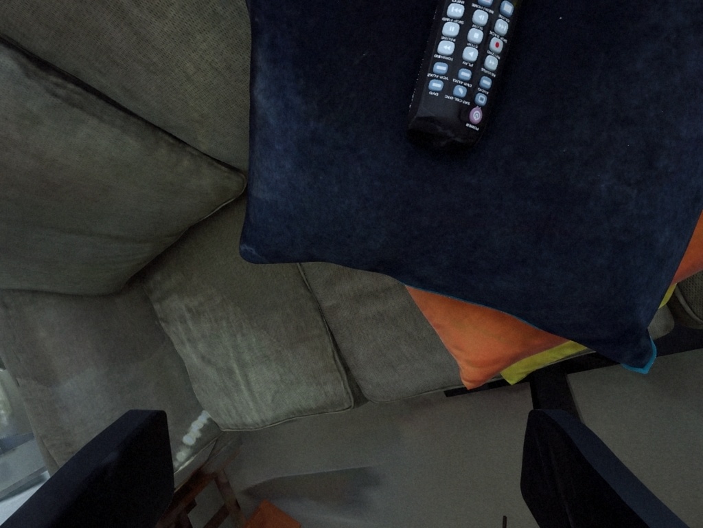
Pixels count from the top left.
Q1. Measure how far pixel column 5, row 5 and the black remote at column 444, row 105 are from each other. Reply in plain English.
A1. About 0.488 m, straight-line.

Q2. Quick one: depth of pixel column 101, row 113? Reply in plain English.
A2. Somewhere near 0.463 m.

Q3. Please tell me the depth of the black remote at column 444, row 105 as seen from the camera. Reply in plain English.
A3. Close to 0.183 m.

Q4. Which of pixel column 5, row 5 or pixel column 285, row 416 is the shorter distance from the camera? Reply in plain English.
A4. Pixel column 5, row 5 is closer.

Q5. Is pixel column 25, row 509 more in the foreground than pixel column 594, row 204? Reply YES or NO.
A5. YES

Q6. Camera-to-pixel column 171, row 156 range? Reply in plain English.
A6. Looks like 0.552 m.

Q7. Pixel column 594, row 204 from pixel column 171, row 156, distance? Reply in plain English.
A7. Around 0.603 m, point to point.

